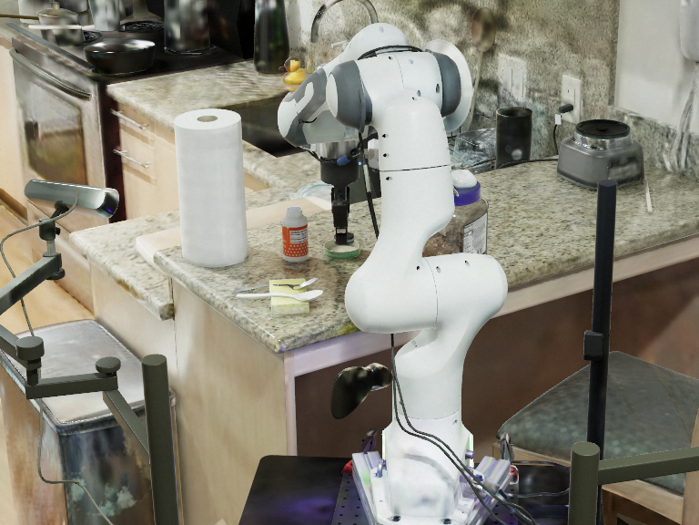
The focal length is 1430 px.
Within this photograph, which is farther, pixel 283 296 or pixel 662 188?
pixel 662 188

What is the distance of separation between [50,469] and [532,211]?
115.9 cm

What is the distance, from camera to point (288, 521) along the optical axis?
93.33 inches

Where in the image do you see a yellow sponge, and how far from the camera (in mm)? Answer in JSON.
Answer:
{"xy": [288, 304], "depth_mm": 2572}

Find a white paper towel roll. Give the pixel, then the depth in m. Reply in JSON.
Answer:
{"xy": [209, 176], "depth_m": 2.719}

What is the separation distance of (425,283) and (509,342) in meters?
1.341

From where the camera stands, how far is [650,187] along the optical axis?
3.172 m

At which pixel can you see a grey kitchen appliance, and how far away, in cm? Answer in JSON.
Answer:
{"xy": [612, 154], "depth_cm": 312.7}

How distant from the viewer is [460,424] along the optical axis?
228.7 cm

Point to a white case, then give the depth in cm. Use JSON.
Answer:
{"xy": [460, 177], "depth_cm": 266.6}

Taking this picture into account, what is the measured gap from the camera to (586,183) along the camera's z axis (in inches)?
124.07

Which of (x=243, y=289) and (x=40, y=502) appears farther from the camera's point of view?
(x=40, y=502)

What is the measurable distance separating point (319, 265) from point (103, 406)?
21.86 inches

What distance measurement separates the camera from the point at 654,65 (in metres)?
3.253

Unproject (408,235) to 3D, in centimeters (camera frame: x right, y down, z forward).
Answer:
(8.8, -4.0, 215.0)

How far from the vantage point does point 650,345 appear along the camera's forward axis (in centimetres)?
345.0

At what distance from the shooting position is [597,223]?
6.273 feet

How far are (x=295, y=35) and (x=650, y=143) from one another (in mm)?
1623

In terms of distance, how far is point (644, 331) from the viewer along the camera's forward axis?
136.03 inches

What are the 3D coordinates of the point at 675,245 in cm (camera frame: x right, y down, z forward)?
(68.3, -3.5, 298.9)

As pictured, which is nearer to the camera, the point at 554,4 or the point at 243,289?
the point at 243,289
